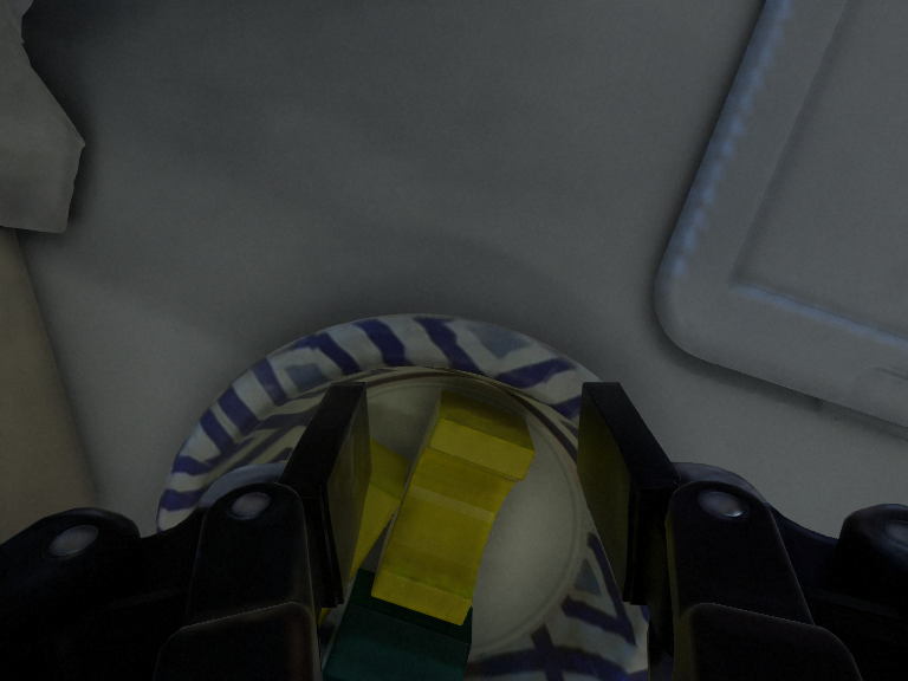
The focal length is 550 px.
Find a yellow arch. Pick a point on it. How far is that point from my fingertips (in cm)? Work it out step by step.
Where the fingertips would meet: at (473, 417), depth: about 11.6 cm
Yellow arch: at (467, 455), depth: about 15.3 cm
Ahead = object depth - fingertip depth = 15.3 - 11.6 = 3.7 cm
Right of the fingertips: about 0.0 cm
Down from the fingertips: about 1.6 cm
Total distance = sqrt(ahead^2 + right^2 + down^2) = sqrt(3.7^2 + 0.0^2 + 1.6^2) = 4.0 cm
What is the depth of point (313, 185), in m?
0.17
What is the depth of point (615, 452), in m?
0.09
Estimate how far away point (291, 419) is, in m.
0.16
